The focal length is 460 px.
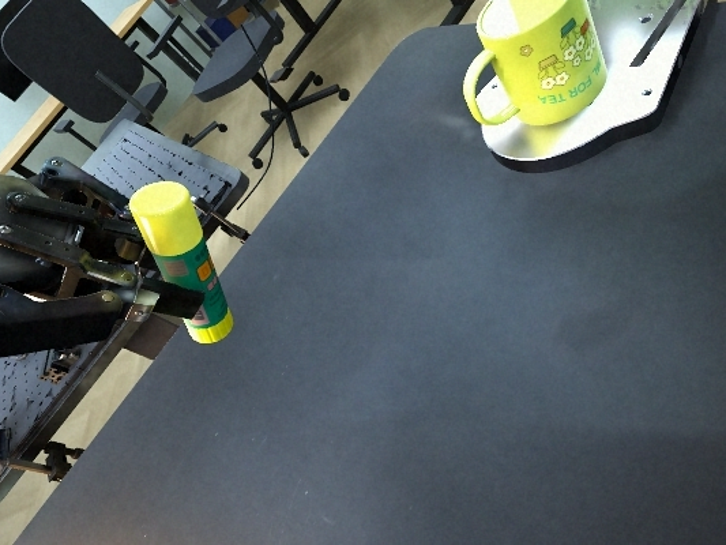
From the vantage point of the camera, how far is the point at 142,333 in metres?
0.873

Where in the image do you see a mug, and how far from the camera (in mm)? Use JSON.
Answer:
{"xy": [534, 59], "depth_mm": 362}

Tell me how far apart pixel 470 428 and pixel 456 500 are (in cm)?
5.0

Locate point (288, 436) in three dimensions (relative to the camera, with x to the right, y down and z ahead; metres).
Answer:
(-0.070, 0.155, 0.437)

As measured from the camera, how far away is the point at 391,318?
1.430 feet

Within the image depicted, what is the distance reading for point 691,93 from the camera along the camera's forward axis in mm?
368

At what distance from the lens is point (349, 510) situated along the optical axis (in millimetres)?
362

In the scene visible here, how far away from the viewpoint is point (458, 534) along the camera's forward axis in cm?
30.5

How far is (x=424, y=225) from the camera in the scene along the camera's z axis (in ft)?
1.553

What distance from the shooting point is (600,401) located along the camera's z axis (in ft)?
0.967

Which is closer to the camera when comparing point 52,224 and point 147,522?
point 52,224

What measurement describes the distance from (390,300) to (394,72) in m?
0.389

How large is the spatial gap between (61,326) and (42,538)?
1.773ft

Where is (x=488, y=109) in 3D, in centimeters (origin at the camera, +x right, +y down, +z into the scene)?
(13.1, -17.0, 47.5)

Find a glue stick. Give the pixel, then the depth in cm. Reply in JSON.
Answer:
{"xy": [200, 274], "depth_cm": 27.8}

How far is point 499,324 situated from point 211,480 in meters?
0.326

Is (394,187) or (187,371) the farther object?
(187,371)

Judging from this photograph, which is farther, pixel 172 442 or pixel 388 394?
pixel 172 442

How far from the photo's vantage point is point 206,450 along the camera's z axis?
1.623 ft
